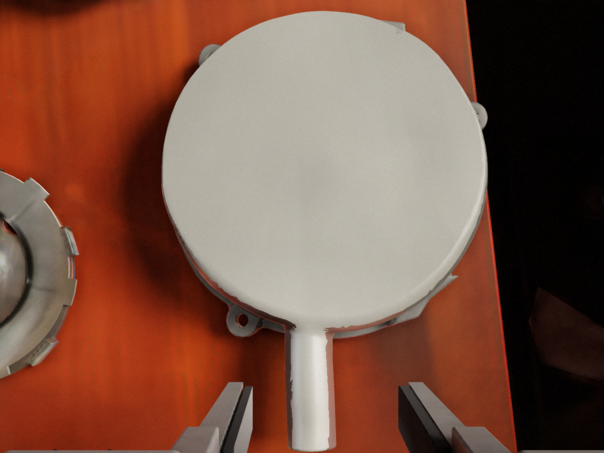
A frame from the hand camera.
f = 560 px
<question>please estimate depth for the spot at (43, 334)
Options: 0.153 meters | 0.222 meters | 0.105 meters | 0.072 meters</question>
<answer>0.222 meters</answer>
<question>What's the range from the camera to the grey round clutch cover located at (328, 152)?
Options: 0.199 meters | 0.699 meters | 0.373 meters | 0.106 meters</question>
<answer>0.199 meters</answer>
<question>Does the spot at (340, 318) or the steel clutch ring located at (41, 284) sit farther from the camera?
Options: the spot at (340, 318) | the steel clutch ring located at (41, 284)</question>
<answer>the steel clutch ring located at (41, 284)</answer>
